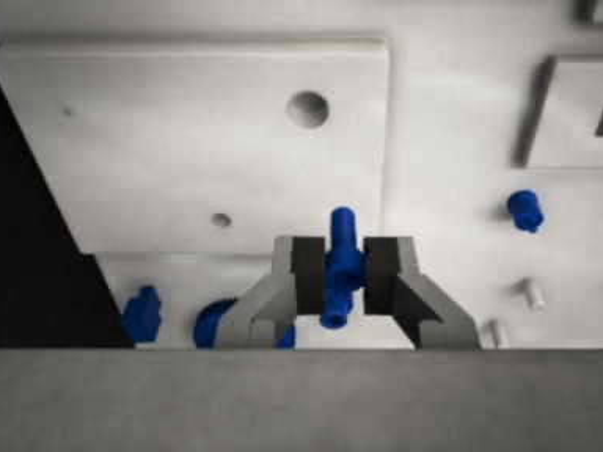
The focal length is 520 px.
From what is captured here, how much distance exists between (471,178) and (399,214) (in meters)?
0.039

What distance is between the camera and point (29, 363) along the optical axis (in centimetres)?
11.1

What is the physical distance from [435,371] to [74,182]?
19.2cm

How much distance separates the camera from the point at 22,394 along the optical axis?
10.4 centimetres

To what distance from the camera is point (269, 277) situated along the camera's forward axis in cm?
13.8

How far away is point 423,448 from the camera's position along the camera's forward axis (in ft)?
0.302

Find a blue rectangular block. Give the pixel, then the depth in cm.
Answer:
[142,311], 28.7 cm

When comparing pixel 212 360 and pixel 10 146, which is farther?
pixel 10 146

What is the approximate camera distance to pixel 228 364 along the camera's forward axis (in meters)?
0.108

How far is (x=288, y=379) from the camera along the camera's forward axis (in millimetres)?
104

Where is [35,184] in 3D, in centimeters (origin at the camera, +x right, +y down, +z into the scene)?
(-13.2, -2.1, 26.6)

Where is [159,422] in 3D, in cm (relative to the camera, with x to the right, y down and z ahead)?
(-2.6, 3.7, 9.9)

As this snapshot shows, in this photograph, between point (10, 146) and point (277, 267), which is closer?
point (277, 267)

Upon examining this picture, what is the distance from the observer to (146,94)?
206 mm

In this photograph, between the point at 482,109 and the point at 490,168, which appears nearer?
the point at 482,109

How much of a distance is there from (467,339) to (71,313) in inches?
11.25

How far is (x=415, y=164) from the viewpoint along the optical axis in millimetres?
236

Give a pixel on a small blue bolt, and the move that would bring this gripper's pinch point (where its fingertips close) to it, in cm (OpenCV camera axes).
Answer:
(349,256), offset (0.1, 0.2, -1.2)
